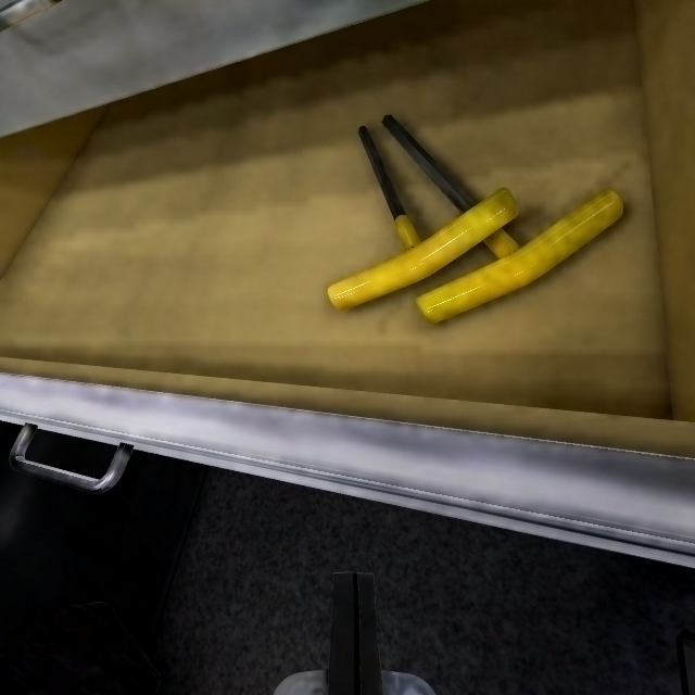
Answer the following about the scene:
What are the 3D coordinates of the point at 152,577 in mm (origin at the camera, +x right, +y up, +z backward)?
(-428, -504, -875)

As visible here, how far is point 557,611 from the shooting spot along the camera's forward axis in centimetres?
60.8

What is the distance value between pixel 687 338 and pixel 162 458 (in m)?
1.072

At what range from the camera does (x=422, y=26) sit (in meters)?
0.403

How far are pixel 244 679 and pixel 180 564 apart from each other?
266 mm

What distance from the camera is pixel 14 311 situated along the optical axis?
456 mm

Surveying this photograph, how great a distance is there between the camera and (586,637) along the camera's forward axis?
58.4 cm

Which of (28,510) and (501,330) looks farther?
(28,510)

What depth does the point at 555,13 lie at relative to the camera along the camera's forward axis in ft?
1.112

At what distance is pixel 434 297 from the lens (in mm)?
240

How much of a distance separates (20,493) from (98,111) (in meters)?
0.648

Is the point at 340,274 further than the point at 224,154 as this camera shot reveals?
No

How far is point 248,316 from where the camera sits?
318 millimetres

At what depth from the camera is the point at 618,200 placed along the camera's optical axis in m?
0.225

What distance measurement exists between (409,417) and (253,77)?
51.7 centimetres

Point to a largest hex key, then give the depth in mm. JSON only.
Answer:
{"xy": [458, 293], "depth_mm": 236}

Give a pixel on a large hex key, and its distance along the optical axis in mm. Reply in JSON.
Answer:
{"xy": [424, 256], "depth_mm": 245}

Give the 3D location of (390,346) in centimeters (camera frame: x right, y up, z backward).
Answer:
(2.8, 0.0, -25.9)

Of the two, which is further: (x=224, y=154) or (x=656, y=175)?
(x=224, y=154)
